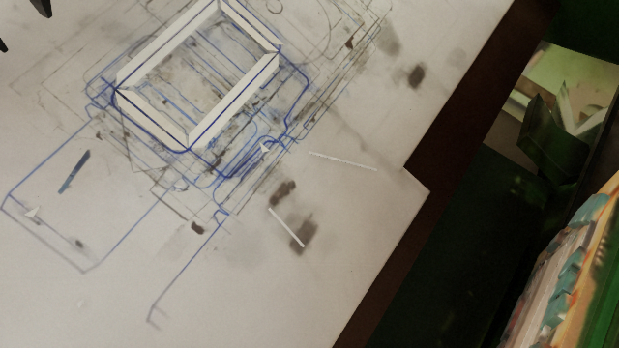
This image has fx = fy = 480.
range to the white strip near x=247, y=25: 547 mm.
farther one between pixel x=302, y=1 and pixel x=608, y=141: Pixel x=608, y=141.
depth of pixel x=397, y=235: 559 mm.
